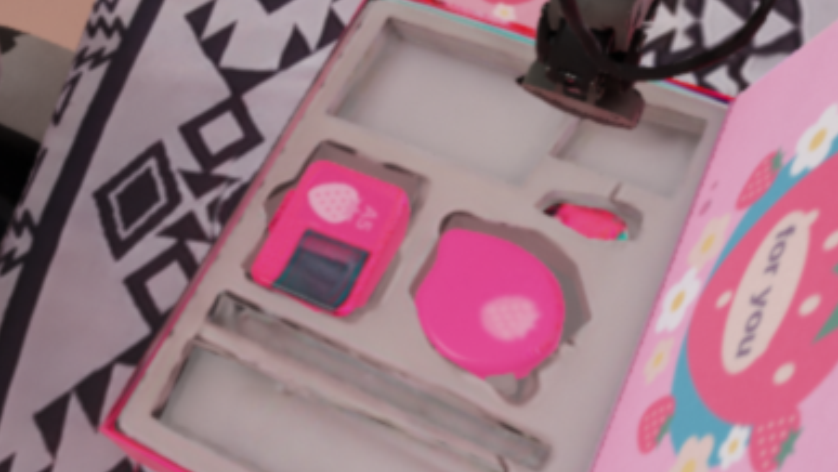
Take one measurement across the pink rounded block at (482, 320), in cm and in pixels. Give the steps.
Actual size ≈ 7.1 cm
Endpoints: (457, 363), (524, 251)
Apparent size = √((524 − 457)² + (363 − 251)²) = 131 px
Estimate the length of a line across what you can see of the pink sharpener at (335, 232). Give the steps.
Actual size ≈ 8.3 cm
Endpoints: (302, 302), (363, 174)
Apparent size = √((363 − 302)² + (302 − 174)²) = 142 px
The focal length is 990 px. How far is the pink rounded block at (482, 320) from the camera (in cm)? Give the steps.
Depth = focal length × actual size / apparent size = 990 × 7.1 / 131 = 53.7 cm
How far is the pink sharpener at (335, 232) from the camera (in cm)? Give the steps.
Depth = focal length × actual size / apparent size = 990 × 8.3 / 142 = 57.9 cm
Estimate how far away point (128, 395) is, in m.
0.52
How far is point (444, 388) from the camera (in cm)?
49.6
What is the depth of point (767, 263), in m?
0.40
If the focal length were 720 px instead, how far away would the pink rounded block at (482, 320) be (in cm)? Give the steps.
Depth = focal length × actual size / apparent size = 720 × 7.1 / 131 = 39.0 cm
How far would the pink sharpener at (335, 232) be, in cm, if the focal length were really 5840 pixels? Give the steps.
Depth = focal length × actual size / apparent size = 5840 × 8.3 / 142 = 341.4 cm
